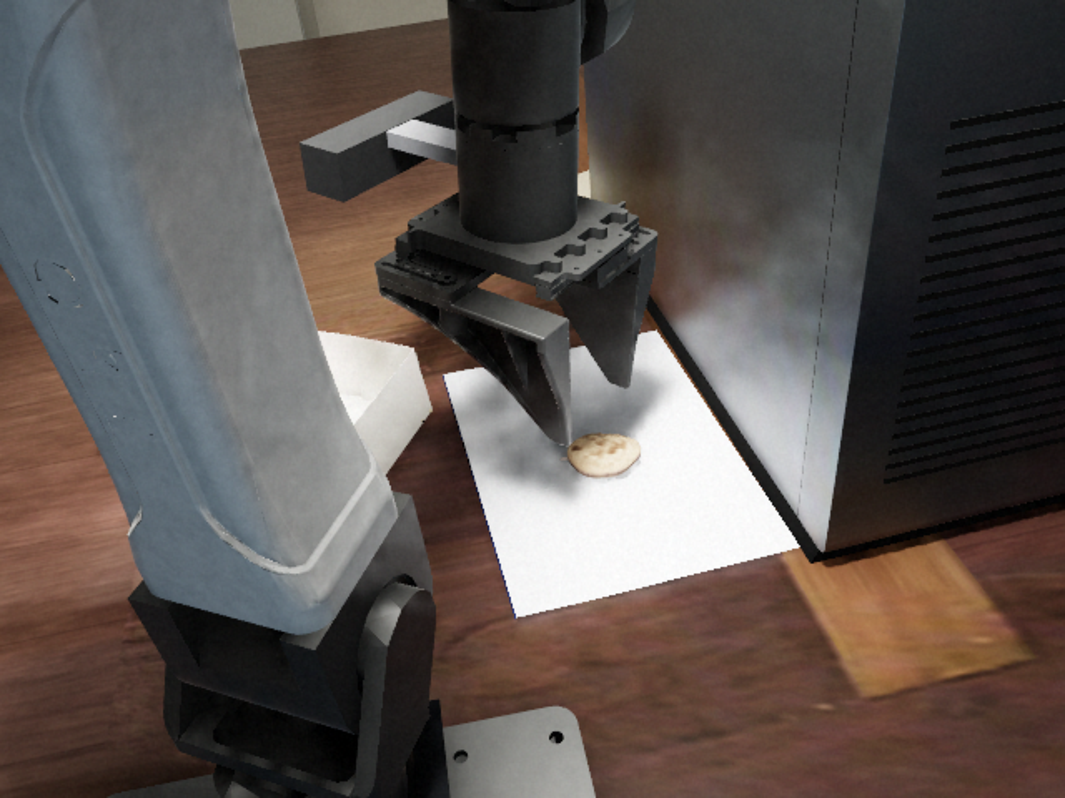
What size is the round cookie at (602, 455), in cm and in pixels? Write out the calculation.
Real span ≈ 4.1 cm
Endpoints: (567, 455), (640, 455)
Apparent span = 640 - 567 = 73 px
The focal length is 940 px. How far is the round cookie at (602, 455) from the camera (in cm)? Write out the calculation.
Distance = focal length * real span / apparent span = 940 * 4.1 / 73 = 52.8 cm
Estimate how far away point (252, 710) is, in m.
0.331
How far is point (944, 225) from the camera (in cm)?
35.8
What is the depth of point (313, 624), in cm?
26.5
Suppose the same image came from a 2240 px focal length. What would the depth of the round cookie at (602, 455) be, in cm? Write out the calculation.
Distance = focal length * real span / apparent span = 2240 * 4.1 / 73 = 125.8 cm
